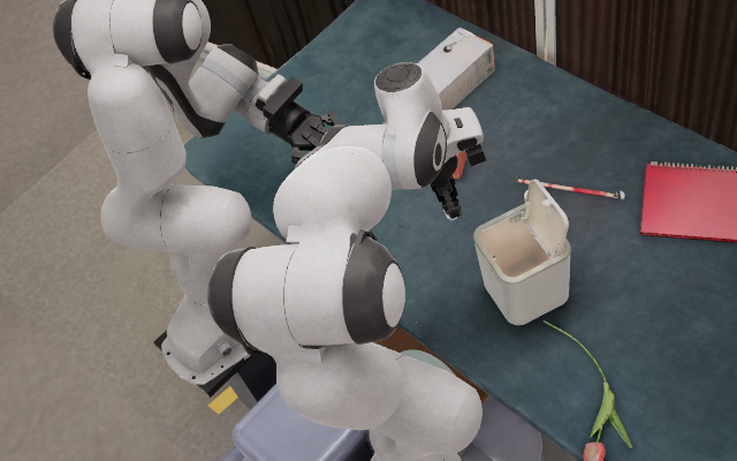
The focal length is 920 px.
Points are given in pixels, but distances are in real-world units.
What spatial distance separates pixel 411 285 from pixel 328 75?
62.3 centimetres

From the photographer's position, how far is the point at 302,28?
2.82 meters

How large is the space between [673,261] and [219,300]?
1.02m

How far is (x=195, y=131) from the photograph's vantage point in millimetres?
1714

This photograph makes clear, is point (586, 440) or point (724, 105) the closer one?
point (586, 440)

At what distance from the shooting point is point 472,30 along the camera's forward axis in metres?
2.15

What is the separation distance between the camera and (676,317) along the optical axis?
5.378 ft

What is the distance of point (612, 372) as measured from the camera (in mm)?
1601

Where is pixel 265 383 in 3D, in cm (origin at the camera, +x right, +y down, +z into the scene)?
(-20.8, 30.8, 186.5)

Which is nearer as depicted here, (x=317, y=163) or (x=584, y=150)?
(x=317, y=163)

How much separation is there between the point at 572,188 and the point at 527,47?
57.5 centimetres

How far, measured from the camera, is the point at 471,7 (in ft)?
7.56

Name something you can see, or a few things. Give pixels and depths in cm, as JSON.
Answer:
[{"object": "red spiral notebook", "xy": [705, 197], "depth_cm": 175.9}, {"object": "tulip", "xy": [609, 401], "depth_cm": 155.9}, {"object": "white trash bin", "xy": [526, 261], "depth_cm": 175.7}]

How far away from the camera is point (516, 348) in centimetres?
166.1

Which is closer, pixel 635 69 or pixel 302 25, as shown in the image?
pixel 635 69

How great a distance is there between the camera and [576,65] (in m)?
2.22

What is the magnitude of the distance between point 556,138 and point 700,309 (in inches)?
18.79

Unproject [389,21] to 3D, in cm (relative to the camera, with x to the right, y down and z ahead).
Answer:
(5.1, -50.3, 222.1)
